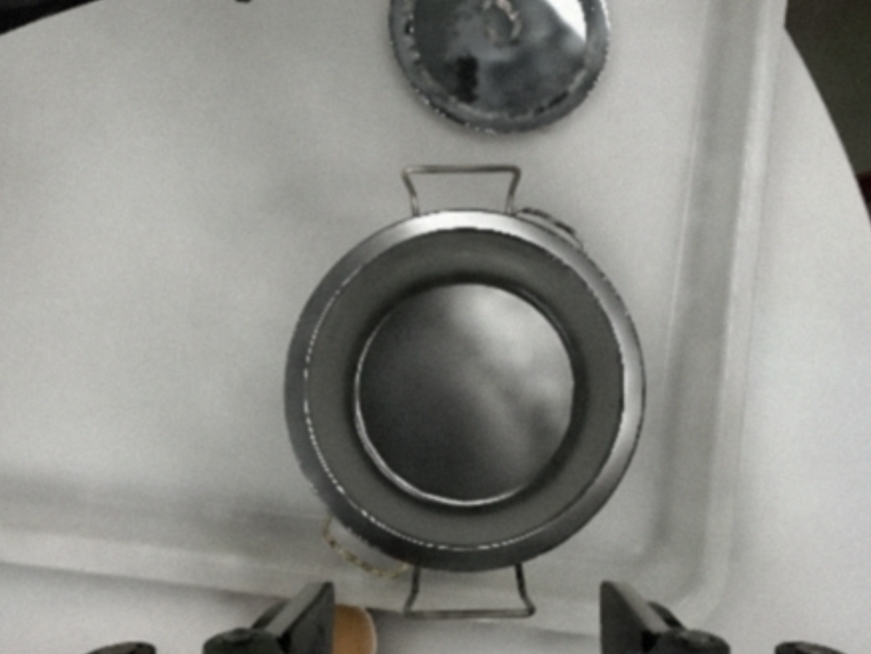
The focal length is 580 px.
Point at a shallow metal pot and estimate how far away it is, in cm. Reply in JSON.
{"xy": [481, 335], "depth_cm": 20.6}
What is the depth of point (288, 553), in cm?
22.3
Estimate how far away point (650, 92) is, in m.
0.275
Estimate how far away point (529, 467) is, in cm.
19.9
